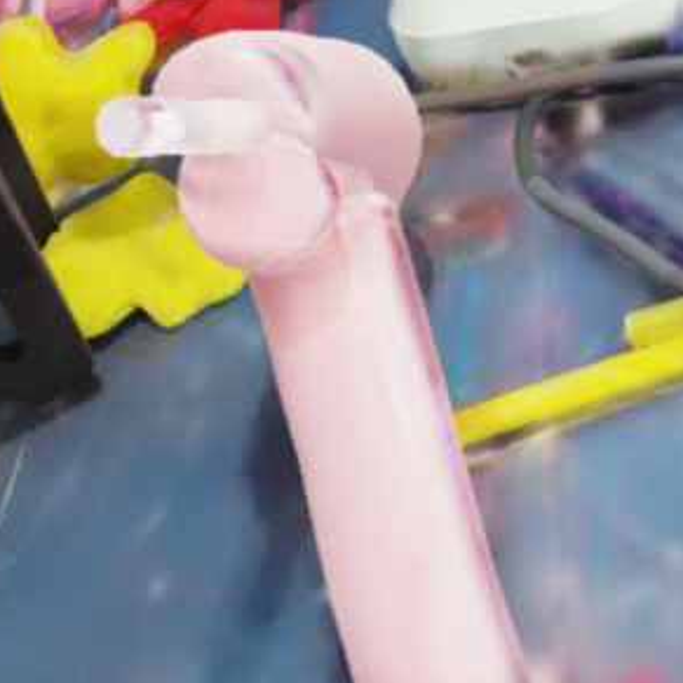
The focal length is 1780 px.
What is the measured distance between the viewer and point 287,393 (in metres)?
0.27

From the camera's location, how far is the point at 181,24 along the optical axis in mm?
422

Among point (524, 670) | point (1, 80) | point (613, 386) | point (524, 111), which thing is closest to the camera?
point (524, 670)

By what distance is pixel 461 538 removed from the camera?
257 mm

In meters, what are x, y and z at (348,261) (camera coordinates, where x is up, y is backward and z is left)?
(0.012, -0.265, -0.001)

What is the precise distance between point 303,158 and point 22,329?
0.11 meters

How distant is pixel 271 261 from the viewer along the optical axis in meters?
0.25

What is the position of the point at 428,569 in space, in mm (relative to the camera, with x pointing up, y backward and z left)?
(-33, -256, -12)

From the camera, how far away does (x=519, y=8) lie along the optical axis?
35.9 centimetres

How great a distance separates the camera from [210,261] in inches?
14.45

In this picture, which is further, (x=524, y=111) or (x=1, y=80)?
(x=1, y=80)

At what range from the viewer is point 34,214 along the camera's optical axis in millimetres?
383

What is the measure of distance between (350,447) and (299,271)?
27mm

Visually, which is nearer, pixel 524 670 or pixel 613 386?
pixel 524 670

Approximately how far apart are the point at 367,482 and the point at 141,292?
11.9 cm

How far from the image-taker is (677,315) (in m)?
0.31

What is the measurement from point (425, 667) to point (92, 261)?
0.15 meters

